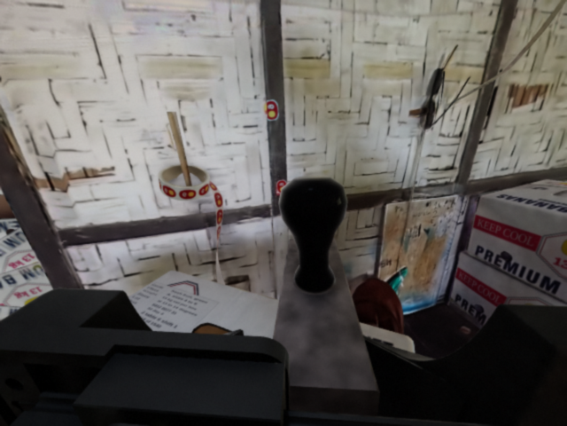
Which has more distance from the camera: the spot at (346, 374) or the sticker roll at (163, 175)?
sticker roll at (163, 175)
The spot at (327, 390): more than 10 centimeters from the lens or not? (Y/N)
N.
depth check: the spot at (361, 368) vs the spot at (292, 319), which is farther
spot at (292, 319)
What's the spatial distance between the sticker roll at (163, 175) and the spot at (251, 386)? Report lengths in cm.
51.6
